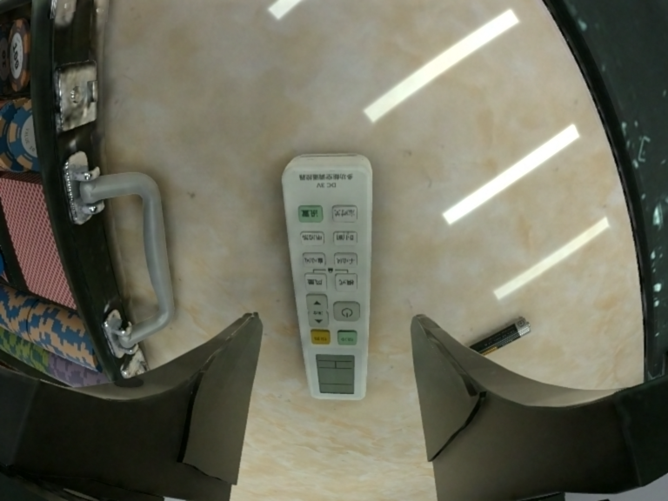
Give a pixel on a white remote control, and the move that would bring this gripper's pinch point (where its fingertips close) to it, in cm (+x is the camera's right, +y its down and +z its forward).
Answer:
[331, 249], offset (-0.1, -2.4, 0.7)

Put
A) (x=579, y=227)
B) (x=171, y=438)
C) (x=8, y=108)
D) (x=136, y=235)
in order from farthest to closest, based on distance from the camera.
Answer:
(x=136, y=235), (x=579, y=227), (x=8, y=108), (x=171, y=438)

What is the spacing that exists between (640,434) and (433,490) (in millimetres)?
429

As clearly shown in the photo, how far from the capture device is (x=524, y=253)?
16.1 cm

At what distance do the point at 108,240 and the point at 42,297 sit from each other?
99 mm

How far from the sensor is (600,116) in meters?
0.132

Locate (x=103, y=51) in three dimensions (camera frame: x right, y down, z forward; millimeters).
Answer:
(-111, -96, 118)

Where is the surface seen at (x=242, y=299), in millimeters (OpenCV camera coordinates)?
(-53, 28, 190)

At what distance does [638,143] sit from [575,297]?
100 millimetres

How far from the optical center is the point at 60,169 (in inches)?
4.47

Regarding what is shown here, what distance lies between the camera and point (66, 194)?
121 millimetres

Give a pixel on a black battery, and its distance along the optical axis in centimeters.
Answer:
(517, 332), 17.8 centimeters

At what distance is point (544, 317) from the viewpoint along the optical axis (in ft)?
0.601

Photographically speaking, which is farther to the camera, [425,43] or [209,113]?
[209,113]

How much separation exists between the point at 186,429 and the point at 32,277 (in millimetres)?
195

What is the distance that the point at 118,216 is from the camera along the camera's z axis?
16.7cm

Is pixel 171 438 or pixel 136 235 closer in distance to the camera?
pixel 171 438

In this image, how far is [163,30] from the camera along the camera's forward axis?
0.380 ft

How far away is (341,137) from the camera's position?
0.140 metres
